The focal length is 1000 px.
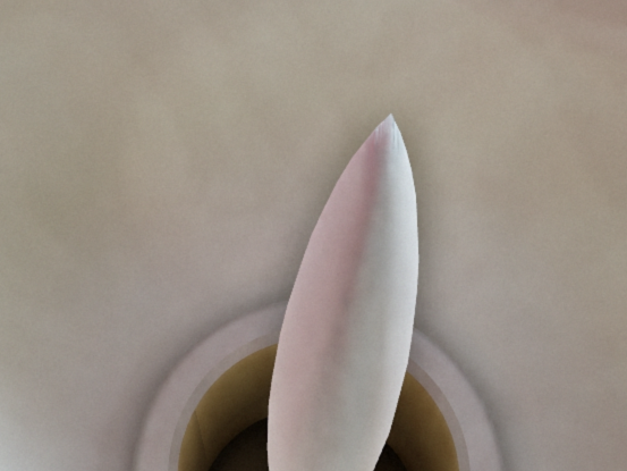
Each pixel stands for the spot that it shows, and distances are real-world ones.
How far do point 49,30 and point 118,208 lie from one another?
1.0cm

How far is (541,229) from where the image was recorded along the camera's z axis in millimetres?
52

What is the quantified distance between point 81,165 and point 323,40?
0.045 feet

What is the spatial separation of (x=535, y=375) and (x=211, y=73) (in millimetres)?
23

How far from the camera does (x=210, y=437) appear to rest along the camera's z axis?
59 mm

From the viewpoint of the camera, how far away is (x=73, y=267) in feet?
0.163

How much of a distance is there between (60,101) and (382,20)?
0.65 inches

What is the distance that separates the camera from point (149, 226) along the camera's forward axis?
0.170ft

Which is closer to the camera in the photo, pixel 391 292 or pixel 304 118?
pixel 391 292

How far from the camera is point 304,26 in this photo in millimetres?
49

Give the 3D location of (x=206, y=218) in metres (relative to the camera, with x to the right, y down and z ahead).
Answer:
(-0.006, -0.001, 0.053)

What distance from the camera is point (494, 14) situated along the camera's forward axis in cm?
5.0

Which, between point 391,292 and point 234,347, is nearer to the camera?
point 391,292

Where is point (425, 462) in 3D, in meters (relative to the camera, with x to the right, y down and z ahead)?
(0.007, 0.013, 0.058)

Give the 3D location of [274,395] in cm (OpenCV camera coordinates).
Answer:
(-0.1, 0.5, 3.3)

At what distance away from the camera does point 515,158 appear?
0.052 meters

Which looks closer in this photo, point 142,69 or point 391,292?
point 391,292

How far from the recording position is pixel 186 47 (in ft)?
0.157

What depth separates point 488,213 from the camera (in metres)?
0.053
